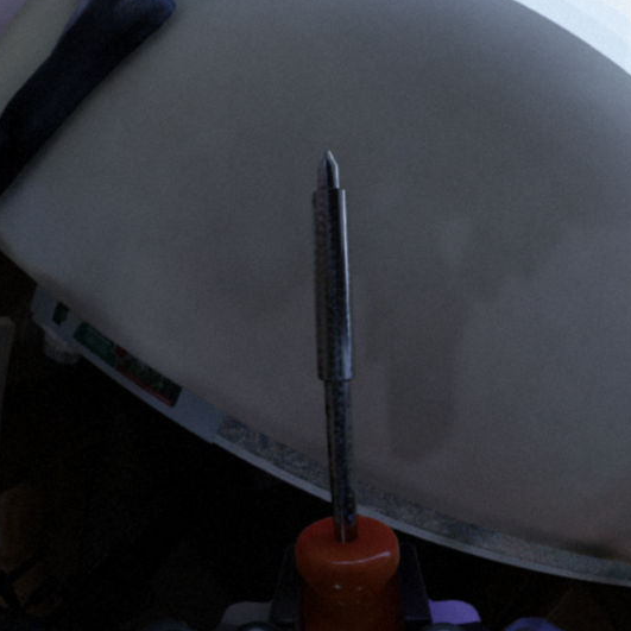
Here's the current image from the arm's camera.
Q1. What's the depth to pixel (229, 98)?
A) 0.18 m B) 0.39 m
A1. A)

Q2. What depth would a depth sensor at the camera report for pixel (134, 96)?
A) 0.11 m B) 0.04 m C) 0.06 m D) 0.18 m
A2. D)

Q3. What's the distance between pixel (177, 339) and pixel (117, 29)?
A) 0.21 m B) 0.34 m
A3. A)

